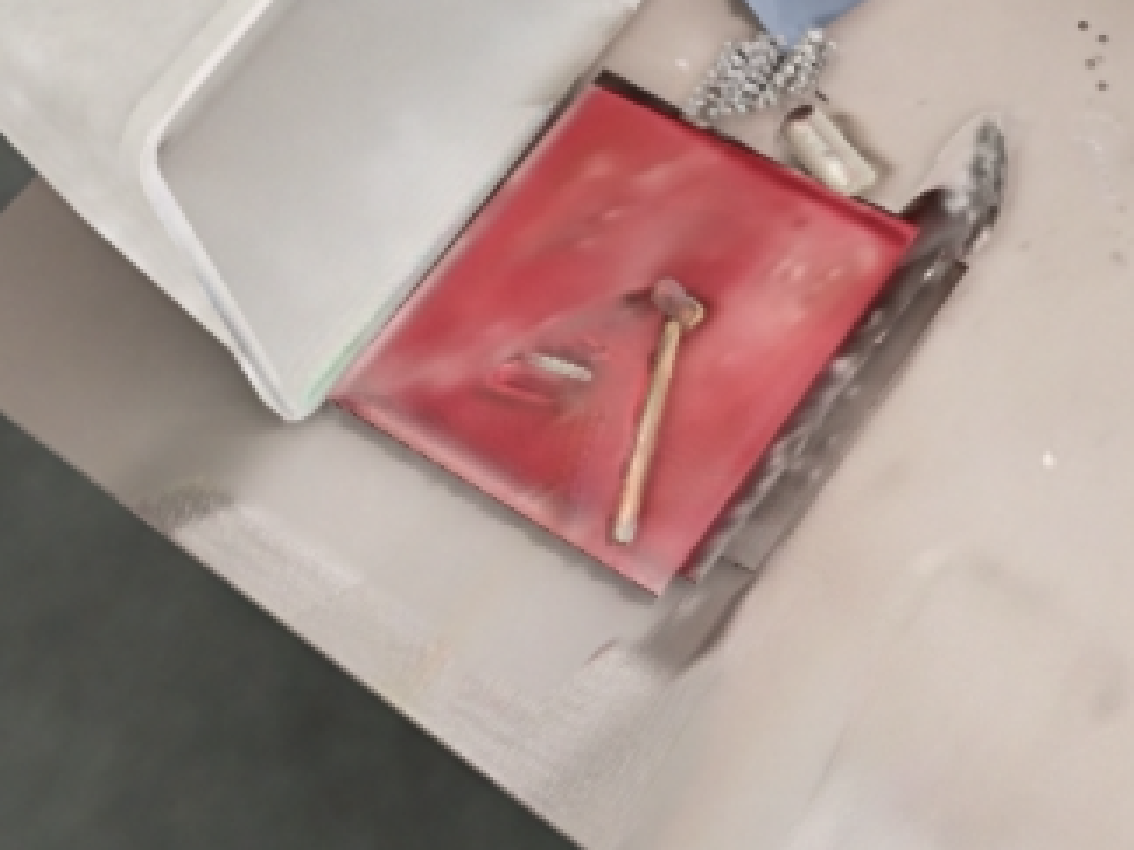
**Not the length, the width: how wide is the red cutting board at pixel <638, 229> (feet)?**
1.4

